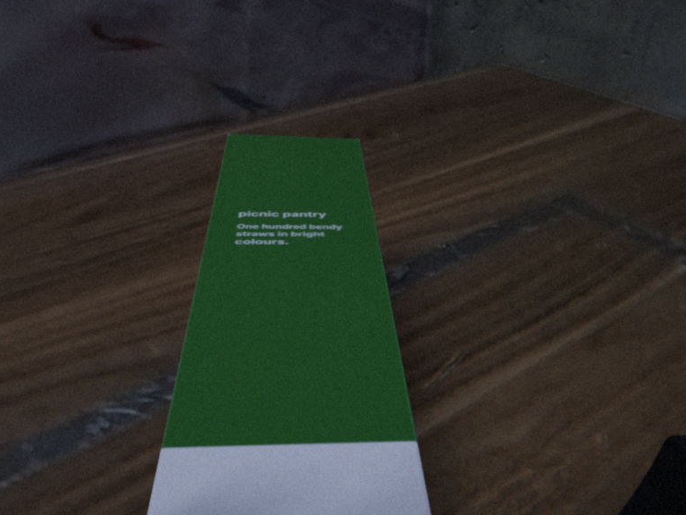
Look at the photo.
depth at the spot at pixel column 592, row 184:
47.4 centimeters
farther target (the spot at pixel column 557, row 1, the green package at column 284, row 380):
the spot at pixel column 557, row 1
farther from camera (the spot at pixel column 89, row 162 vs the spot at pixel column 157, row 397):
the spot at pixel column 89, row 162
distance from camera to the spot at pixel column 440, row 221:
41.9 centimeters
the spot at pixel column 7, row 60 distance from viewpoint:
40.8 centimeters
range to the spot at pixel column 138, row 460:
24.8 centimeters
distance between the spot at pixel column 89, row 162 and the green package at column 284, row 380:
38.5 centimeters
